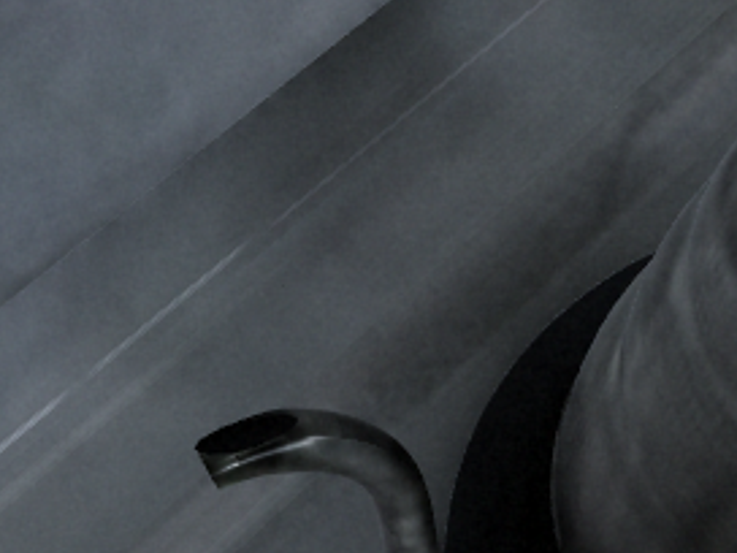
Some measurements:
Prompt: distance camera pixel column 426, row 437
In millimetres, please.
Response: 408

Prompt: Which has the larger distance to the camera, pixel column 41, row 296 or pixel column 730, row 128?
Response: pixel column 730, row 128

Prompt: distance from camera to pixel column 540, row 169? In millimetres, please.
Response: 447

